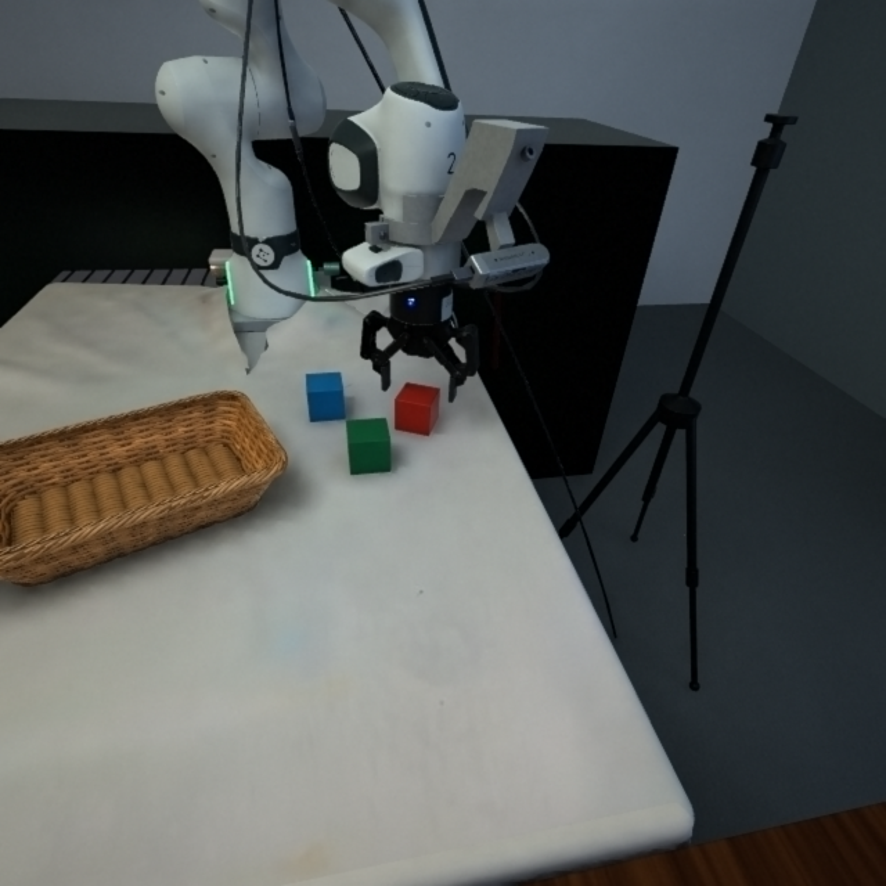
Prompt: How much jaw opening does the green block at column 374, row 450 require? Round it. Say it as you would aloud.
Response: Five centimetres.

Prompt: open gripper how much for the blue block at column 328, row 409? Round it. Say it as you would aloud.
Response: Five centimetres.

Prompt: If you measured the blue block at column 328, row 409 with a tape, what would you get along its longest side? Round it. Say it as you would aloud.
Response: Seven centimetres.

